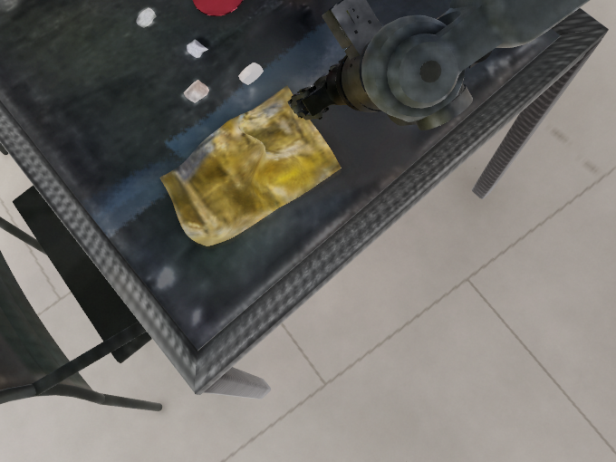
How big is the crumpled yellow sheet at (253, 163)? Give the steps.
Actual size ~ 24.5 cm
Endpoints: (176, 212), (315, 126)
Apparent size = sqrt((315 - 176)**2 + (212 - 126)**2) = 163 px
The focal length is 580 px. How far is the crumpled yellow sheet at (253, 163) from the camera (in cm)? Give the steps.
Distance = focal length * actual size / apparent size = 580 * 24.5 / 163 = 87.2 cm
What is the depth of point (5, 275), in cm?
114.8
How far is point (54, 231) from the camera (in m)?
1.187
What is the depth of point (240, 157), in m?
0.866
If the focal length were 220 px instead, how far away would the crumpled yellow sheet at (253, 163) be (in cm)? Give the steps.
Distance = focal length * actual size / apparent size = 220 * 24.5 / 163 = 33.1 cm
